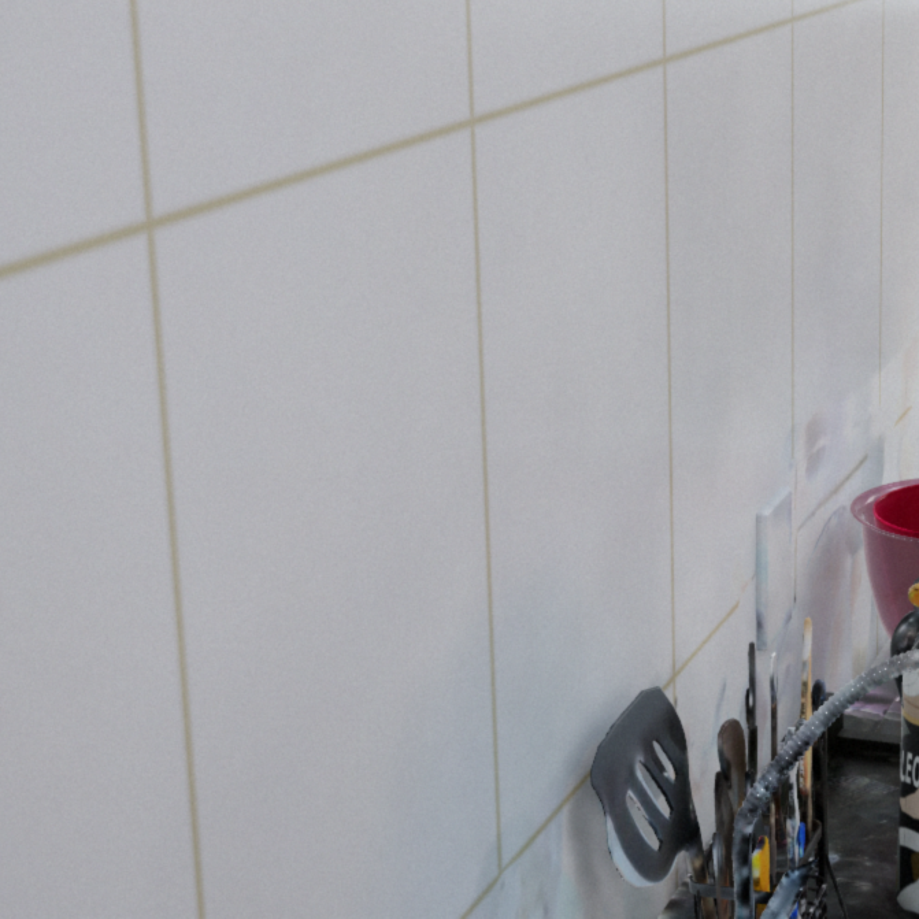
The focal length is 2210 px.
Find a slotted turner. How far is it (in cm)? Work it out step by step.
Pixel: (627, 730)
Edge pixels: (629, 705), (658, 883)
Apparent size = √((658 - 629)² + (883 - 705)²) = 180 px
Physical size ≈ 12.4 cm
Depth = focal length · physical size / apparent size = 2210 · 12.4 / 180 = 152.2 cm
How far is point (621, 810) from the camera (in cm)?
145.7
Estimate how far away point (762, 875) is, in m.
1.550
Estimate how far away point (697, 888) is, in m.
1.565
